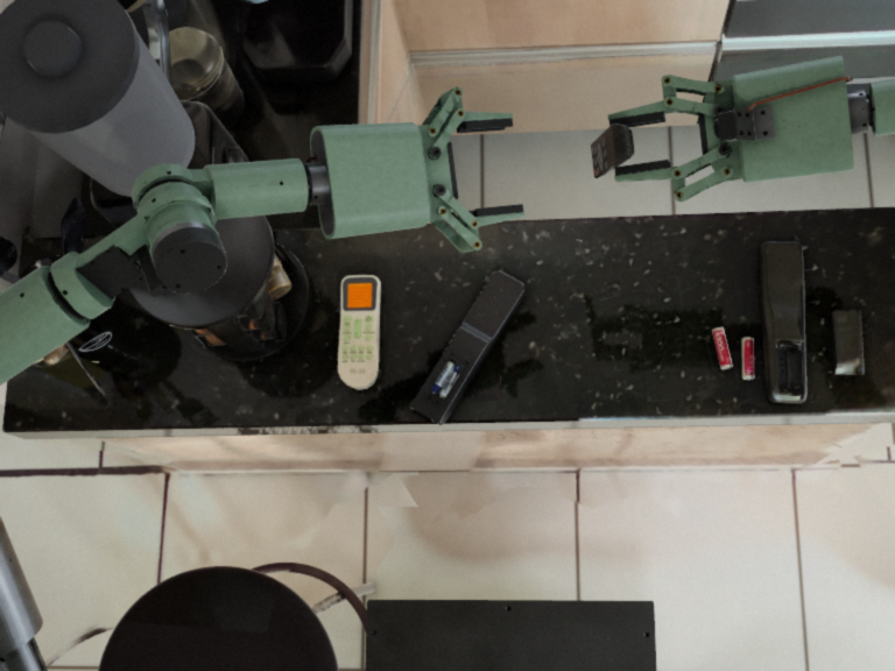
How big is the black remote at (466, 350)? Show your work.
Real size ≈ 20.8 cm
Edges: (425, 417), (513, 277)
Size in the image = sqrt((513 - 425)^2 + (417 - 277)^2) = 165 px
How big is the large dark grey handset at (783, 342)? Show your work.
Real size ≈ 20.2 cm
Edges: (780, 241), (786, 402)
Size in the image = sqrt((786 - 780)^2 + (402 - 241)^2) = 161 px
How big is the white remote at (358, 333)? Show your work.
Real size ≈ 14.7 cm
Edges: (356, 390), (361, 275)
Size in the image = sqrt((361 - 356)^2 + (390 - 275)^2) = 115 px
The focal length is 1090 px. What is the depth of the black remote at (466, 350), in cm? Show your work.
Distance = focal length * real size / size in the image = 1090 * 20.8 / 165 = 137.4 cm
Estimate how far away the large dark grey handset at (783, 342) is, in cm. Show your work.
Distance = focal length * real size / size in the image = 1090 * 20.2 / 161 = 136.8 cm
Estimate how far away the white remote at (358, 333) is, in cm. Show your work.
Distance = focal length * real size / size in the image = 1090 * 14.7 / 115 = 139.3 cm
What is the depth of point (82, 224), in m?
1.267
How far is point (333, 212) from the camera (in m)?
0.957
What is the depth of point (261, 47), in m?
1.647
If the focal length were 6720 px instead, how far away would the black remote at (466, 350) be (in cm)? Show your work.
Distance = focal length * real size / size in the image = 6720 * 20.8 / 165 = 847.1 cm
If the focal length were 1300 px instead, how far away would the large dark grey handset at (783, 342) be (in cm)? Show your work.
Distance = focal length * real size / size in the image = 1300 * 20.2 / 161 = 163.1 cm
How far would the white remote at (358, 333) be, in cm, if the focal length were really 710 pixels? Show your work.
Distance = focal length * real size / size in the image = 710 * 14.7 / 115 = 90.8 cm
